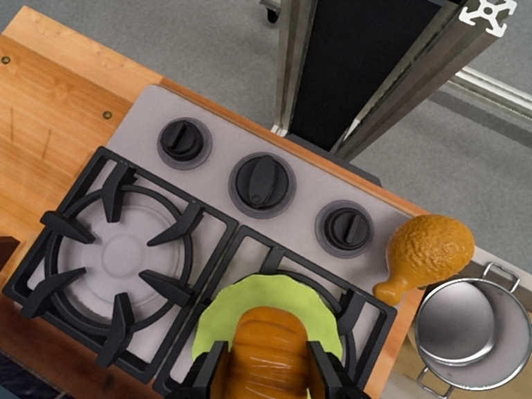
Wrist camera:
Query: how should u move the fingers to reach the orange brown chicken drumstick (side, height, depth)
Measure in m.
Result: Shift 0.115 metres to the right, 0.059 metres up and 0.035 metres forward.
Query: Estimate the sideways and vertical offset of the knob at x=176, y=137 from the gripper's line of sight. Measure in m.
Result: Slide 0.077 metres to the left and 0.146 metres up.
Query: would 0.082 metres of forward travel leave the gripper short of the silver metal pot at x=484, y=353
(Y/N)
Result: Y.
Query: How far is the knob at x=176, y=137 in front of your fingers, counting only the gripper's forward direction, in m?
Result: Looks like 0.056 metres.
